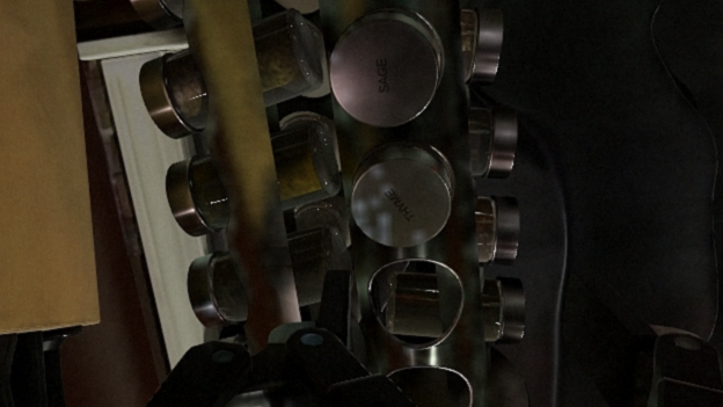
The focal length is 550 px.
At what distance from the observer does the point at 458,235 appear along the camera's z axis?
0.27m

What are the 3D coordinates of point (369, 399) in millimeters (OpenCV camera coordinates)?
(1, 32, 90)

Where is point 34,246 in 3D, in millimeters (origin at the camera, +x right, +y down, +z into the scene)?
(-122, 16, 198)

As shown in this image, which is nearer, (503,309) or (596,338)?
(596,338)

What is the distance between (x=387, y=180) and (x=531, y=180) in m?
0.37

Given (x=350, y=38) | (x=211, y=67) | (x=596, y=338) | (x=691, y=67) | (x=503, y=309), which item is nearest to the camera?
(x=596, y=338)

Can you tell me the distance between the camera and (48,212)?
212 mm

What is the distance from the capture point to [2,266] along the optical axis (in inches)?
6.97

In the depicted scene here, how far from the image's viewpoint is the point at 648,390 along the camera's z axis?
0.12m

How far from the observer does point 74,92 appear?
0.838 feet

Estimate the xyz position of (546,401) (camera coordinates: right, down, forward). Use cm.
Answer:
(20.9, 22.6, 64.9)

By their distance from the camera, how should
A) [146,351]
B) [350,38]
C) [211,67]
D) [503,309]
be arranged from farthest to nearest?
[146,351], [503,309], [211,67], [350,38]

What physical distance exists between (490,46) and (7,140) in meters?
0.24

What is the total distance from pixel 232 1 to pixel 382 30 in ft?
0.26

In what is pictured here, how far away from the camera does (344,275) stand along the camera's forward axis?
0.503 feet

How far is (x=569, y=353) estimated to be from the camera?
67.6 centimetres

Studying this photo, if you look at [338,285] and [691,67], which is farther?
[691,67]

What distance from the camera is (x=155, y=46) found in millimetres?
521

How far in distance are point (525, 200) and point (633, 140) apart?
11.7 centimetres

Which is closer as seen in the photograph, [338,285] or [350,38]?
[338,285]

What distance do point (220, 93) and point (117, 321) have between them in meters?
0.37

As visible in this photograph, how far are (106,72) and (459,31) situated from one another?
1.339ft

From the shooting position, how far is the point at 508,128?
32.6 cm
